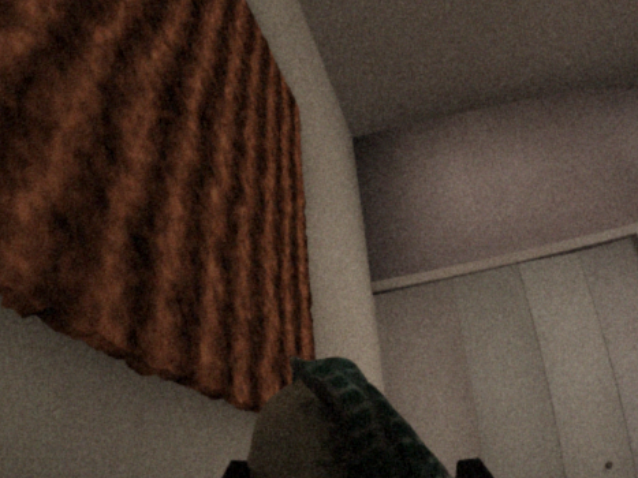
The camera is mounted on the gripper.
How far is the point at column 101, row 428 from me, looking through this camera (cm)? 43.8 centimeters
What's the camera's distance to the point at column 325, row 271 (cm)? 159.6 centimeters
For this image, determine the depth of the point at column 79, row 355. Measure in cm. 43.8 centimeters
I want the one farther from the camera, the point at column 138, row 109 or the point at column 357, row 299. The point at column 357, row 299
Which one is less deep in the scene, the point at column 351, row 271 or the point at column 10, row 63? The point at column 10, row 63
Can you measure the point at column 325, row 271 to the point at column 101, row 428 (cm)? 119.1 centimeters
